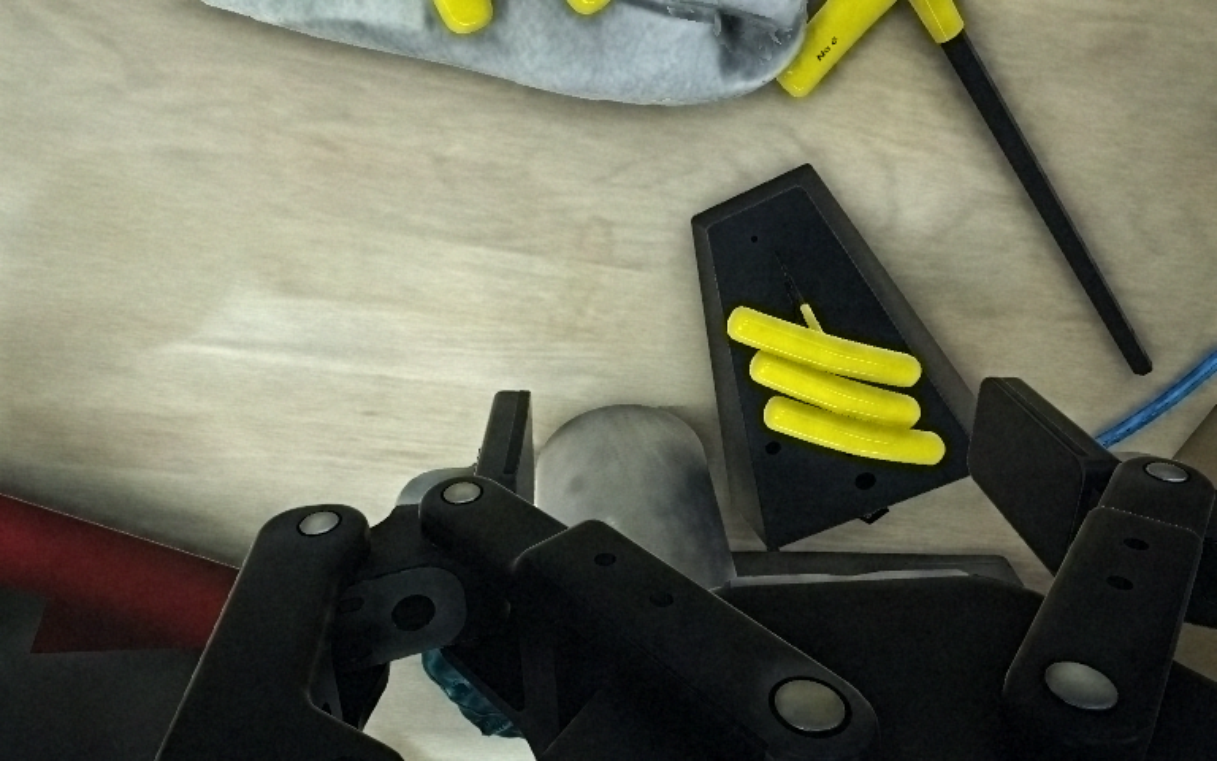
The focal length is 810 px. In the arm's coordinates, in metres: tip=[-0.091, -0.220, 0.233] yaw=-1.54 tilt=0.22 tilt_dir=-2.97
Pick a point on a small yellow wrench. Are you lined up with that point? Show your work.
Small yellow wrench: at (862, 438)
Going straight down, the gripper lands at: (637, 103)
Gap right in the image ≈ 0.077 m
Gap up in the image ≈ -0.099 m
Image right, in the arm's axes = (cos(yaw), sin(yaw)) = (cos(-1.54), sin(-1.54)) = (0.031, -1.000)
Image up, in the arm's axes = (-sin(yaw), cos(yaw)) = (1.000, 0.031)
Move = gap right × image right + gap up × image up = 0.077 × (0.031, -1.000) + (-0.099) × (1.000, 0.031) = (-0.097, -0.080) m
New position = tip + move = (-0.091, -0.220) + (-0.097, -0.080) = (-0.188, -0.300) m
Length of the move = √((-0.097)² + (-0.080)²) = 0.126 m
Lined up (within 0.02 m)? 0.126 ≥ 0.02, so no
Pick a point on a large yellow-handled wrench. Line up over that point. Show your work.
Large yellow-handled wrench: at (1089, 273)
Going straight down, the gripper lands at: (637, 103)
Gap right in the image ≈ 0.233 m
Gap up in the image ≈ -0.097 m
Image right, in the arm's axes = (cos(yaw), sin(yaw)) = (cos(-1.54), sin(-1.54)) = (0.031, -1.000)
Image up, in the arm's axes = (-sin(yaw), cos(yaw)) = (1.000, 0.031)
Move = gap right × image right + gap up × image up = 0.233 × (0.031, -1.000) + (-0.097) × (1.000, 0.031) = (-0.090, -0.236) m
New position = tip + move = (-0.091, -0.220) + (-0.090, -0.236) = (-0.181, -0.456) m
Length of the move = √((-0.090)² + (-0.236)²) = 0.253 m
Lined up to begin with (within 0.02 m)? 0.253 ≥ 0.02, so no
